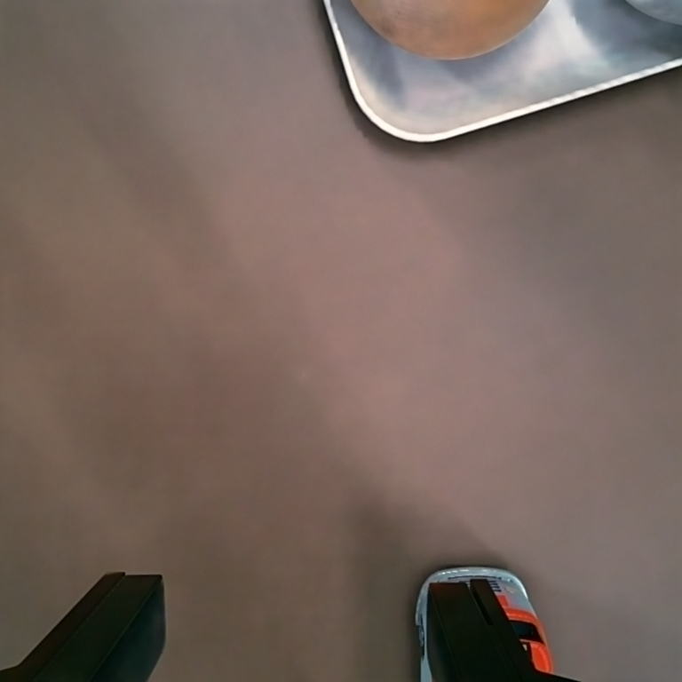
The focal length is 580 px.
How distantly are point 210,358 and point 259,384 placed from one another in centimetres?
2.6

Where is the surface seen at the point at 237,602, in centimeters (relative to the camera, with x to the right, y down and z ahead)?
(-5.0, 12.5, 27.9)

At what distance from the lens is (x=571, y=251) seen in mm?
274

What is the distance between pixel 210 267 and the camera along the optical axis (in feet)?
0.89

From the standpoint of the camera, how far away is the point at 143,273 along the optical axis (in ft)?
0.89

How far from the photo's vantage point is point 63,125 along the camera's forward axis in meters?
0.27

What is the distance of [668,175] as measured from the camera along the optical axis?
0.27 metres

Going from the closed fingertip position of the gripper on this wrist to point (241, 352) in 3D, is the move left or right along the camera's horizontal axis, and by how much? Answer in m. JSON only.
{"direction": "left", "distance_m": 0.035}

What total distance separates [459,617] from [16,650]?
248 millimetres

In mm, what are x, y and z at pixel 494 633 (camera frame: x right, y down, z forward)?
(33, 63, 124)

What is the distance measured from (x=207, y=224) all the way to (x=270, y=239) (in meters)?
0.03

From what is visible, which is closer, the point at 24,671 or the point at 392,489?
the point at 24,671

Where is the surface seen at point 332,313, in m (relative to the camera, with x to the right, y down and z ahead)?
(-0.004, -0.013, 0.273)

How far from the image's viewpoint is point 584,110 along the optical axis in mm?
271

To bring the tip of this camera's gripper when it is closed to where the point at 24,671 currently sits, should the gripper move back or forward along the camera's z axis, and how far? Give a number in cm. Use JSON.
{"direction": "back", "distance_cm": 5.4}

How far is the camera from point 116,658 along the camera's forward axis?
0.379 feet

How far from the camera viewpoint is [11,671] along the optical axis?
10.8 cm

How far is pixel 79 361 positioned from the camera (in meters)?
0.27

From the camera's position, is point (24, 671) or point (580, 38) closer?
point (24, 671)

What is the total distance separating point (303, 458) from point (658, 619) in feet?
0.62

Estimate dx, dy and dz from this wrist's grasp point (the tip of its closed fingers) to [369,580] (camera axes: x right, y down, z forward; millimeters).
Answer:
(25, 44, 117)

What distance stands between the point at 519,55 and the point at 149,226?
0.616 ft

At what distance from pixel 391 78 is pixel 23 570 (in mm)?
287

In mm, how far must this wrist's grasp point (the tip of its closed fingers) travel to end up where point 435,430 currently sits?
131
